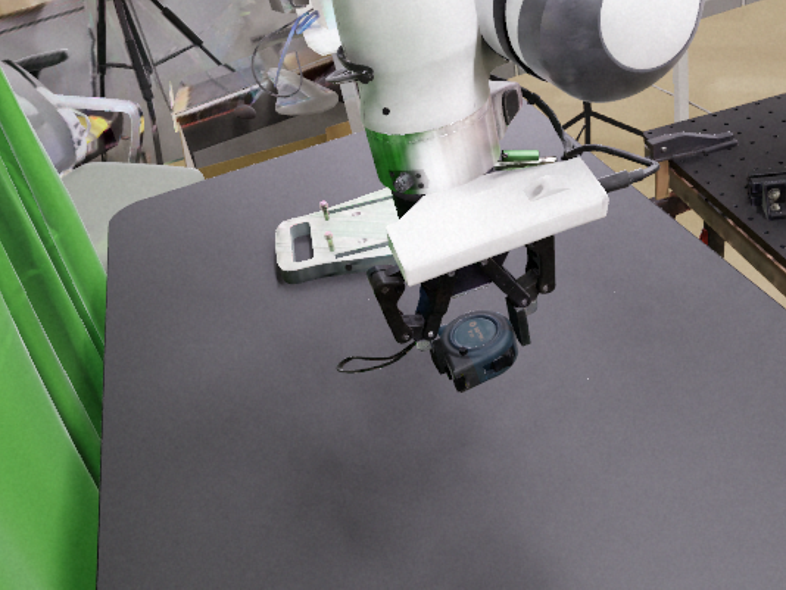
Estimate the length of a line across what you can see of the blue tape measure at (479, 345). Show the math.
Physical size ≈ 5.8 cm
Endpoints: (446, 360), (513, 330)
Size in pixels = sqrt((513 - 446)^2 + (360 - 330)^2) = 73 px
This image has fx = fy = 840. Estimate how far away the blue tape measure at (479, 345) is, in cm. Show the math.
Distance = focal length * physical size / size in pixels = 840 * 5.8 / 73 = 66.7 cm
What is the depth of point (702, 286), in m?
0.863
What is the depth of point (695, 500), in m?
0.656
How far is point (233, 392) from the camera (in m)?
0.899
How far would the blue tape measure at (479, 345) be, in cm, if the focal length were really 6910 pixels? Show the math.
Distance = focal length * physical size / size in pixels = 6910 * 5.8 / 73 = 549.0 cm
